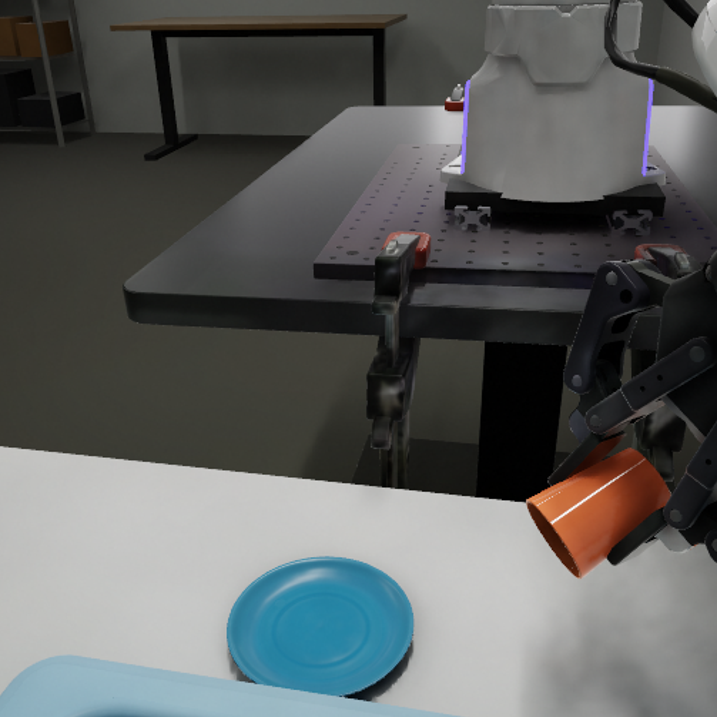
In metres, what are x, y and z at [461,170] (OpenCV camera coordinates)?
(0.087, -0.160, 0.664)

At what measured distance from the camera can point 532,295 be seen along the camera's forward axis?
0.540 m

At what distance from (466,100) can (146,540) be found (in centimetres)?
42.4

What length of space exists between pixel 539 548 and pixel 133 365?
1.854 meters

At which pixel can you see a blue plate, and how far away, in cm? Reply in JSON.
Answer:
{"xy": [325, 640], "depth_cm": 41.0}

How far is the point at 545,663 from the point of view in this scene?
0.398 m

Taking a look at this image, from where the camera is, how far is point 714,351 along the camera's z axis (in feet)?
0.943

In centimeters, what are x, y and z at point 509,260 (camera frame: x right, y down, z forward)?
(11.0, -7.2, 57.0)

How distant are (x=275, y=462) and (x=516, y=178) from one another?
121.4cm

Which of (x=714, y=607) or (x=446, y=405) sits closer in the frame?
(x=714, y=607)

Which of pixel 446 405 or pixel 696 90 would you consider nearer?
pixel 696 90

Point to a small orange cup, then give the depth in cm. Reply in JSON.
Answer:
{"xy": [627, 482], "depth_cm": 33.9}

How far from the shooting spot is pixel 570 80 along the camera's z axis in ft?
1.907

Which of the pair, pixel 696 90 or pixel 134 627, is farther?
pixel 134 627

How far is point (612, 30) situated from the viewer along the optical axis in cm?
34.1

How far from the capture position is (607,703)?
1.233 feet

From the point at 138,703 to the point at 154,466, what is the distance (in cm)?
31.3

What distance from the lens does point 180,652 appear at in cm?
41.1

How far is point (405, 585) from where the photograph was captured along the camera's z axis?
451mm
